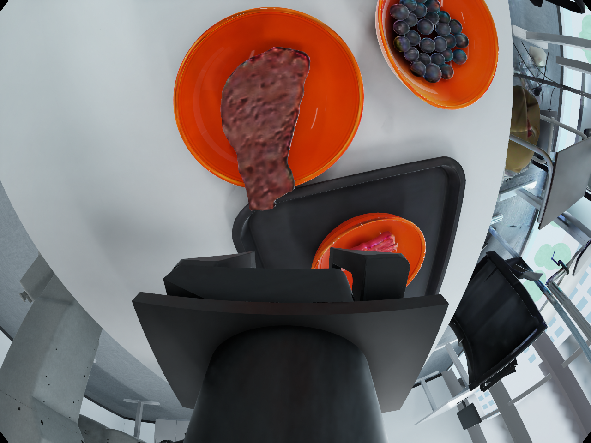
Measured against the claw, the meat slab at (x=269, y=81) lies left.
Along the tool axis, the meat slab sits beyond the tool tip by 47 millimetres.
To be in line with point (x=272, y=236), the fingertips should slide 27 millimetres left.
The left-right offset of point (x=99, y=151) with respect to the end effector is 221 millimetres left.
Lining the jaws up with point (x=294, y=6) requires a translation of 2 millimetres right and 218 millimetres up.
The axial distance from the jaws to point (x=294, y=6) is 73 millimetres.
Looking down the gripper's axis, the fingertips are behind point (x=272, y=236) by 131 millimetres.
